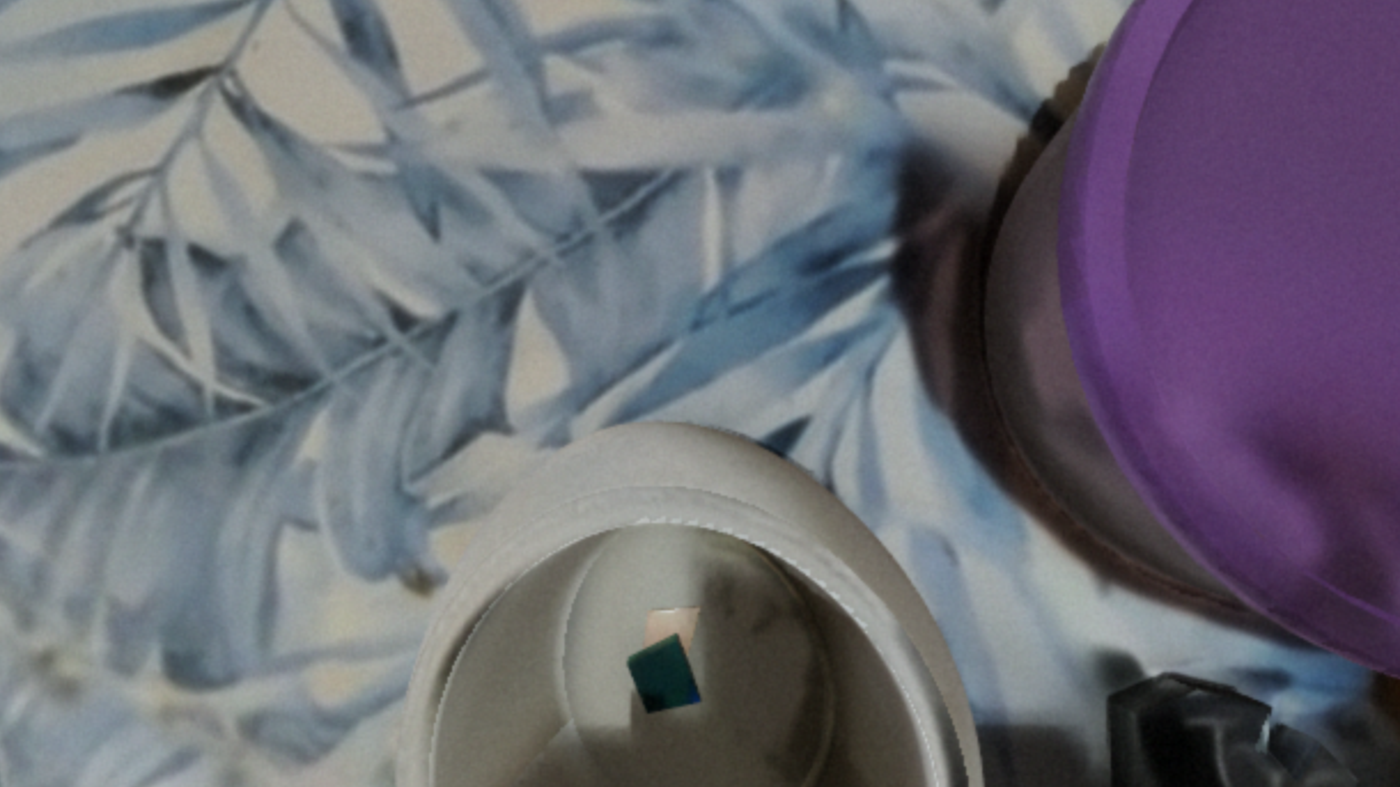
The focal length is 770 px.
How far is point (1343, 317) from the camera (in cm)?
12.5
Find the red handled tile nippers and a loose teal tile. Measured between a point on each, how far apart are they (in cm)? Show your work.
Red handled tile nippers: at (1180, 767), depth ≈ 17.2 cm
Loose teal tile: at (669, 687), depth ≈ 17.7 cm
Gap across the image ≈ 11.5 cm
Depth gap = 17.7 − 17.2 = 0.5 cm
Straight-line distance = √(gap across the image² + depth gap²) = √(11.5² + 0.5²) = 11.5 cm
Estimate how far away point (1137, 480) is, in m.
0.13
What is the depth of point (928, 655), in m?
0.12
